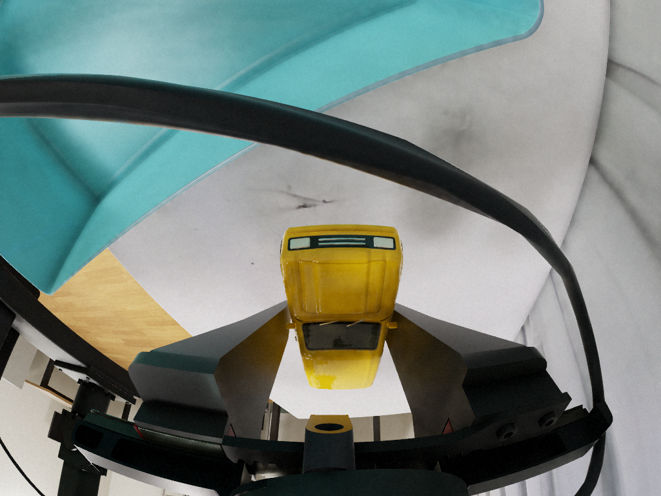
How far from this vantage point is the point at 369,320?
0.373 ft

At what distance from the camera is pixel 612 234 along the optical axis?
0.172 m

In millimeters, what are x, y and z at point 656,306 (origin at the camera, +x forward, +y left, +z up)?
(120, -227, -41)

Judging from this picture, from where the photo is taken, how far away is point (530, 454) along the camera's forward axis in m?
0.063

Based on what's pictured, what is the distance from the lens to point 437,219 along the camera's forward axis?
0.808 ft

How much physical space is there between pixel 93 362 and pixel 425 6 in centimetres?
56.1

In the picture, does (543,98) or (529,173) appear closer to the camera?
(543,98)

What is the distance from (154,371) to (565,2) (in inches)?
10.96

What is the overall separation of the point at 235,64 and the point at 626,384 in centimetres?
37.4

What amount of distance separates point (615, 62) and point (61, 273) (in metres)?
0.454

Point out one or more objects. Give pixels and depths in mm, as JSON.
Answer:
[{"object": "yellow toy car", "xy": [360, 261], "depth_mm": 98}]

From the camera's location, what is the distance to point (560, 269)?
2.34 inches

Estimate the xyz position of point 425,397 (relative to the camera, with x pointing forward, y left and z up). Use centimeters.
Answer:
(9.0, -3.2, -5.0)

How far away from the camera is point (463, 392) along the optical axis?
0.211ft

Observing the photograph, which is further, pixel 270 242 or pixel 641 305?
pixel 270 242

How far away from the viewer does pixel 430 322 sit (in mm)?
99

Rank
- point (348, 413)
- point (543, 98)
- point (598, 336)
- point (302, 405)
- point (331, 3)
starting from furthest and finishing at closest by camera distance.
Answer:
1. point (348, 413)
2. point (302, 405)
3. point (598, 336)
4. point (543, 98)
5. point (331, 3)

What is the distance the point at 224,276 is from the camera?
1.009ft
